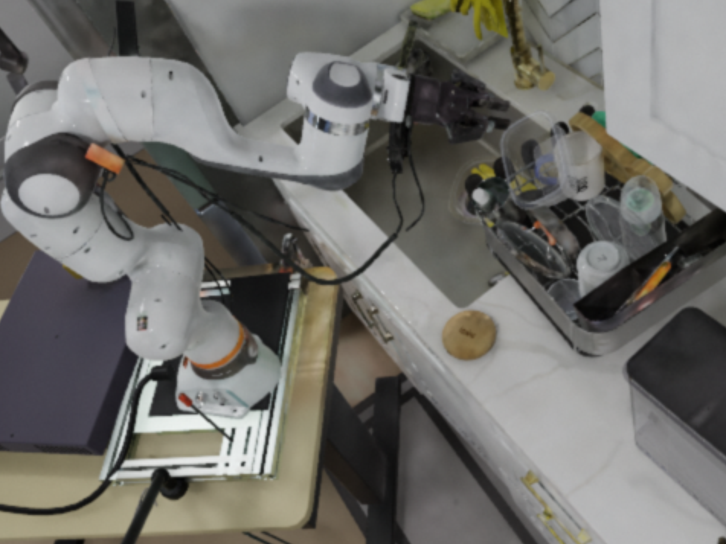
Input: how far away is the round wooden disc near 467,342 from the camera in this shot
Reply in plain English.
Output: Measured from the camera, the round wooden disc near 467,342 is 1.24 m away.
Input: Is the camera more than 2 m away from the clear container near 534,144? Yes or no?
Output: no
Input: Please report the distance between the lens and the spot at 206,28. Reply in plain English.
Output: The spot at 206,28 lies at roughly 1.57 m from the camera.
